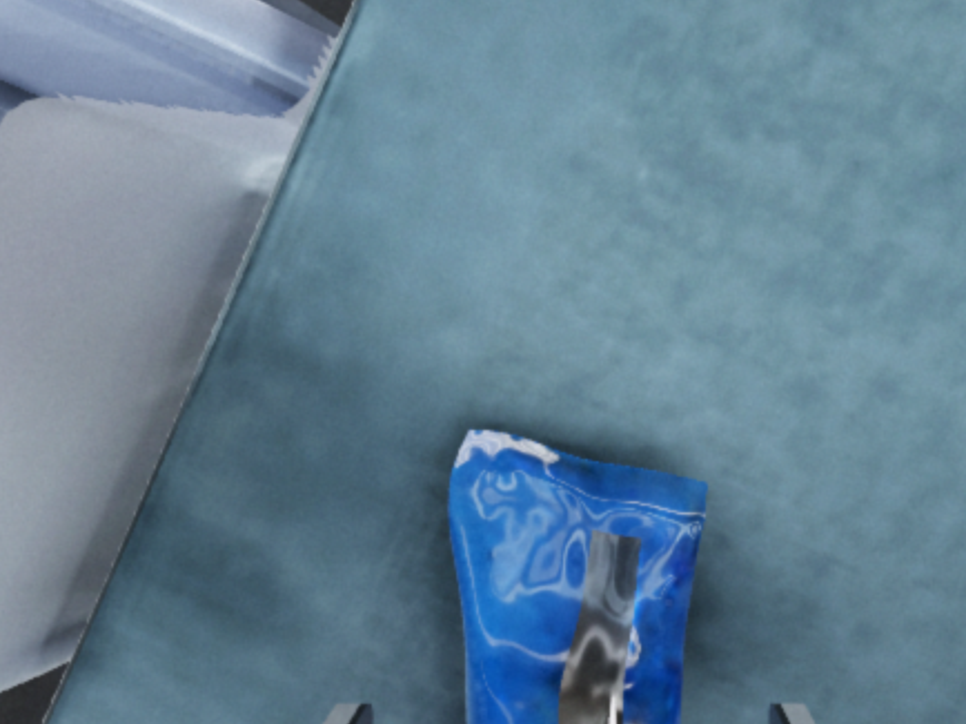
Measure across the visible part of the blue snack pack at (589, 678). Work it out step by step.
Physical size ≈ 4.8 cm
Edges: (465, 676), (683, 681)
Size in pixels = sqrt((683 - 465)^2 + (681 - 676)^2) = 218 px
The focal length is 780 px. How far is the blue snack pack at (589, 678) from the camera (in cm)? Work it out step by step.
Depth = focal length * physical size / size in pixels = 780 * 4.8 / 218 = 17.2 cm
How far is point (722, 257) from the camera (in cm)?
18.9
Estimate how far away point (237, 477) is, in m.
0.196
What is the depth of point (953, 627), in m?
0.200
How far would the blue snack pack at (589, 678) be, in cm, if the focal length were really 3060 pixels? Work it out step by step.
Depth = focal length * physical size / size in pixels = 3060 * 4.8 / 218 = 67.4 cm
